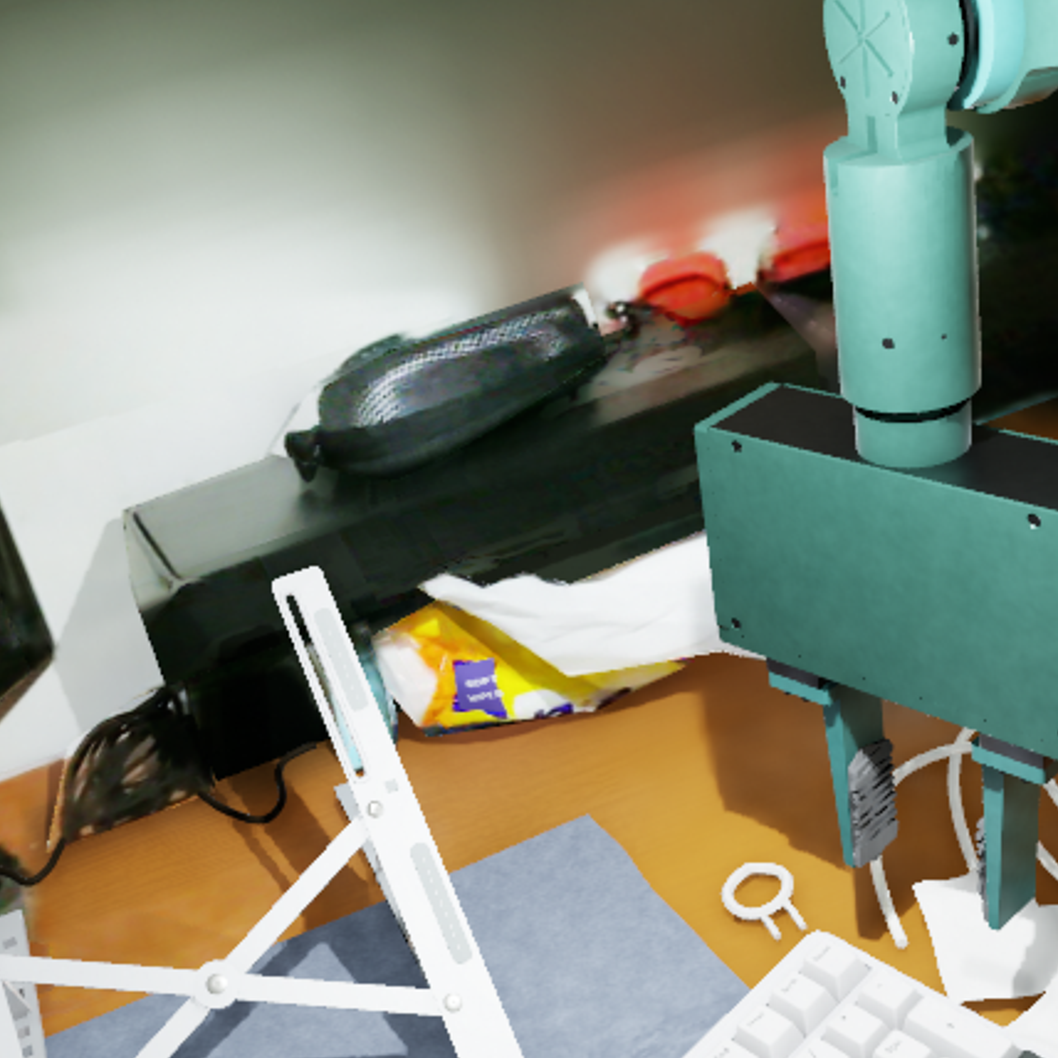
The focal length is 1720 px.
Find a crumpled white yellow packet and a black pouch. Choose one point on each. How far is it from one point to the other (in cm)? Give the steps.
Crumpled white yellow packet: at (517, 666), depth ~ 82.3 cm
Black pouch: at (416, 421), depth ~ 83.2 cm
Gap in the image plane ~ 12.7 cm
Depth gap = 83.2 - 82.3 = 0.9 cm
Total distance = sqrt(gap in the image plane**2 + depth gap**2) = sqrt(12.7**2 + 0.9**2) = 12.7 cm
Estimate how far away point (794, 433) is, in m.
0.578
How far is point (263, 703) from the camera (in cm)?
86.2
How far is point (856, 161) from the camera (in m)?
0.506
